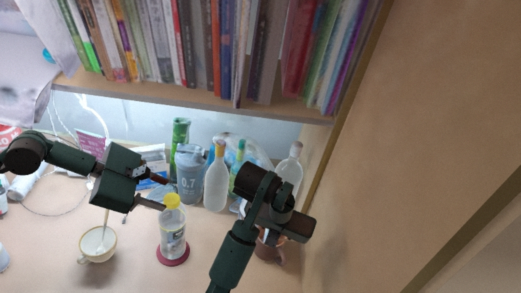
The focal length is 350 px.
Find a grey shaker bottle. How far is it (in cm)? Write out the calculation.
Position in the image: (190, 180)
Opposite edges: (177, 173), (204, 173)
Size in pixels = 204 - 177 = 27 px
Real size ≈ 8.1 cm
Distance = focal length * real size / size in pixels = 350 * 8.1 / 27 = 105.0 cm
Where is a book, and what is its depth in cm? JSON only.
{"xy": [135, 28], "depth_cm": 70.4}
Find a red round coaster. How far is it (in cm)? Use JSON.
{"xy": [186, 253], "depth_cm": 99.3}
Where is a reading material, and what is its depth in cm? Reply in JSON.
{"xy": [62, 43], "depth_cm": 73.5}
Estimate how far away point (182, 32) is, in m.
0.700
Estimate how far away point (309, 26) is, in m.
0.708
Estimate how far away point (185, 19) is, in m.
0.682
